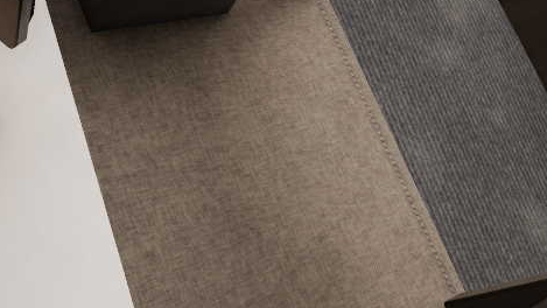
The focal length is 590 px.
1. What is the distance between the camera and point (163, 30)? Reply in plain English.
I'd say 0.547 m.
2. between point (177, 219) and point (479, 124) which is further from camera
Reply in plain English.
Looks like point (479, 124).
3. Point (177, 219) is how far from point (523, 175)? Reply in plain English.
roughly 1.135 m
